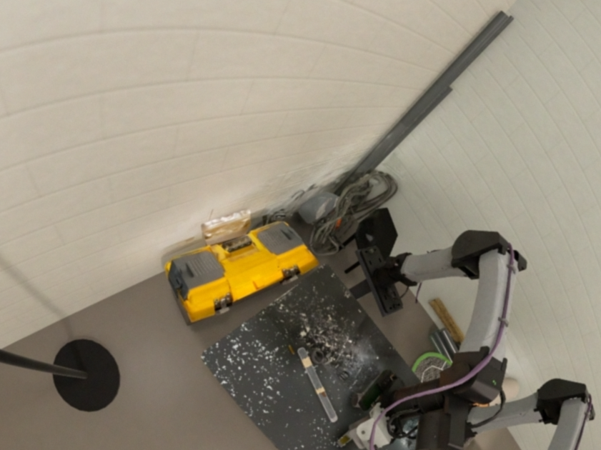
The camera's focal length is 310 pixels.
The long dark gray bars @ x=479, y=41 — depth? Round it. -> 62 centimetres from the camera.
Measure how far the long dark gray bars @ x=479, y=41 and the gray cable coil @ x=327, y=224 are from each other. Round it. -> Just about 68 centimetres.
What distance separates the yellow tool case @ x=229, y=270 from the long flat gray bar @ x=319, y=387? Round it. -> ~35 centimetres
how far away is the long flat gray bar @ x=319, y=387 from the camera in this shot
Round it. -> Looks like 64 centimetres.
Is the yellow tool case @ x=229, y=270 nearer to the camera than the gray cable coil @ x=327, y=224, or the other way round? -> The yellow tool case, by the look of it.
